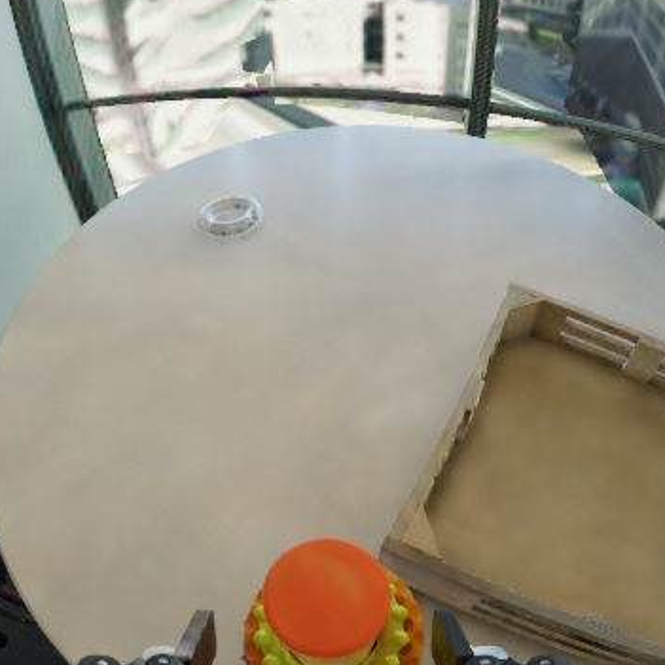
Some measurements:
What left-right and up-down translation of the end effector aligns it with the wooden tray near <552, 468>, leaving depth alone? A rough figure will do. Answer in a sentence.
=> Aiming the tool tip at the wooden tray near <552, 468> without moving forward requires 18 cm to the right and 2 cm up.
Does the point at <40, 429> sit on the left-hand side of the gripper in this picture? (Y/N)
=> Y
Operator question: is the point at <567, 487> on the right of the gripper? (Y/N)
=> Y
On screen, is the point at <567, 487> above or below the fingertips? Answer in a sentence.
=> The point at <567, 487> appears above the fingertips in the image.
